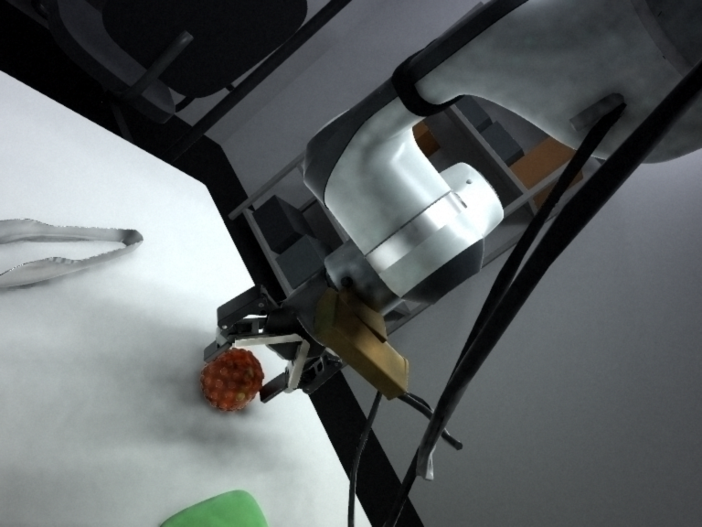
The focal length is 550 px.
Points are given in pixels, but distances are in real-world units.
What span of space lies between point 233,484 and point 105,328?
0.20 meters

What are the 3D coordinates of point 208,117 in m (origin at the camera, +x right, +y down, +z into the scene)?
(-0.262, -0.269, 1.011)

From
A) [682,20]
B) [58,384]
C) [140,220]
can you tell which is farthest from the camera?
[140,220]

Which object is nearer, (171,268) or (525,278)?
(525,278)

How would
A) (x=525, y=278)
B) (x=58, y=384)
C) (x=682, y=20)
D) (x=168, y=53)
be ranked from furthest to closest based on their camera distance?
(x=168, y=53)
(x=58, y=384)
(x=682, y=20)
(x=525, y=278)

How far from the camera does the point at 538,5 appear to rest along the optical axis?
0.999 ft

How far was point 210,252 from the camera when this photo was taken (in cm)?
85.3

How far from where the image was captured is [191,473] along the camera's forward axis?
51.2 centimetres

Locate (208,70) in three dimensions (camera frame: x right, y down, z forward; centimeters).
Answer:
(-48.1, -65.1, 185.2)

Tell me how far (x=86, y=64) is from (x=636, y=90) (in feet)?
5.96

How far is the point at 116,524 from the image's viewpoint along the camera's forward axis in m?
0.41

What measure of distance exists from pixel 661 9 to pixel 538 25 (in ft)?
0.22

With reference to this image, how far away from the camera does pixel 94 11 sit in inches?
78.28

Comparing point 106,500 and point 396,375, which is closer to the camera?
point 106,500

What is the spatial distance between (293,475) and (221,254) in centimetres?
37.7

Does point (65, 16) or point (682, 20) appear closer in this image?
point (682, 20)

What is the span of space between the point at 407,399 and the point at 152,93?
68.50 inches

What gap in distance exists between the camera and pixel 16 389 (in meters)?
0.42

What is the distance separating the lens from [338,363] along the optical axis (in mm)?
623

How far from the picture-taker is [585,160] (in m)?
0.28

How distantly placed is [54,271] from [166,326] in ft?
0.52

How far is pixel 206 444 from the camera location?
0.56 metres

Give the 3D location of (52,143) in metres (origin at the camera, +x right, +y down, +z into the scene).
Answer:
(-0.368, -0.148, 0.676)
